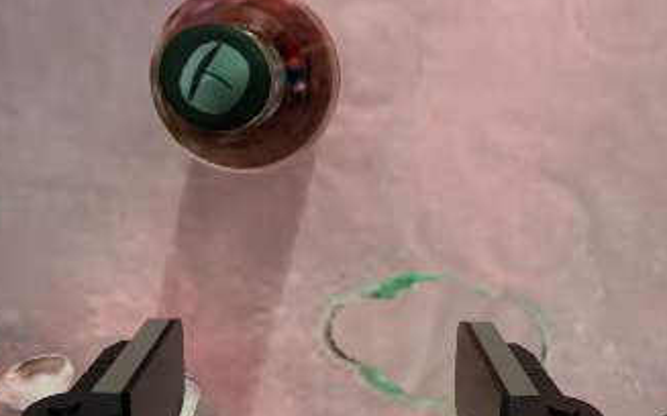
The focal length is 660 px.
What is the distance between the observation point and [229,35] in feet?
0.58

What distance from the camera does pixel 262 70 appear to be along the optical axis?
0.18 m

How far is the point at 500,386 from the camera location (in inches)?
4.51

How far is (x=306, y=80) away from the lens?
21.0 centimetres

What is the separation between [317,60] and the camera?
0.21 m

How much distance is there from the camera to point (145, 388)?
4.74 inches

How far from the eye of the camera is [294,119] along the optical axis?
0.698 ft
